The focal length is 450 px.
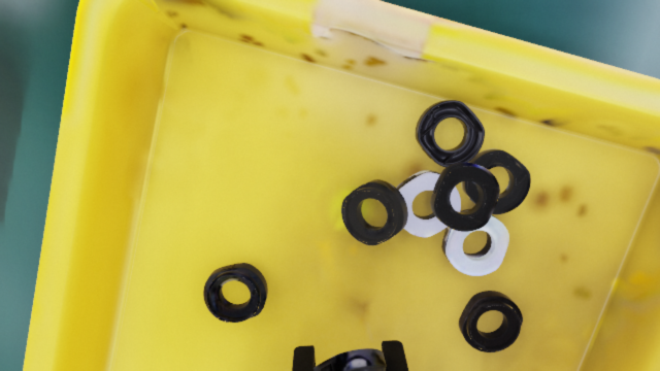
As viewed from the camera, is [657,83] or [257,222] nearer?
[657,83]

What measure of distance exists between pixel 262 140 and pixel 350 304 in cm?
8.4

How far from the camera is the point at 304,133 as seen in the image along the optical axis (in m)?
0.188

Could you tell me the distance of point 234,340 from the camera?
0.207m

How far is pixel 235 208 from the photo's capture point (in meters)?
0.194

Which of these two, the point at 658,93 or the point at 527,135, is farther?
the point at 527,135

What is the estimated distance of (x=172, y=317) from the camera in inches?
8.04

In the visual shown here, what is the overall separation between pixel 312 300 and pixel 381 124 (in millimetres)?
85

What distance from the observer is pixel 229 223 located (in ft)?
0.642

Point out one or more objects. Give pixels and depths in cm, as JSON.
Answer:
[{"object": "black ring", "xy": [349, 217], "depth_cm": 18.8}, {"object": "white ring", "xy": [429, 177], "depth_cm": 18.1}]

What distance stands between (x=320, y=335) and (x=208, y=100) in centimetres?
11.6

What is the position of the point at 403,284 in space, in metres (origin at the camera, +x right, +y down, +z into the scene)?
(0.033, 0.045, 0.202)

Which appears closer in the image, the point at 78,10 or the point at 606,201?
the point at 78,10

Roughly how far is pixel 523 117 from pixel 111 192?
17.0 centimetres

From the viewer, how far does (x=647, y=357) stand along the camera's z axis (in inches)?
7.33

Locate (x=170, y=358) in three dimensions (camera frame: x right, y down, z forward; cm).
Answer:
(-7.4, 8.0, 20.8)

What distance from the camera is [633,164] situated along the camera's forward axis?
19.1 cm

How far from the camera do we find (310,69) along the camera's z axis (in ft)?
0.600
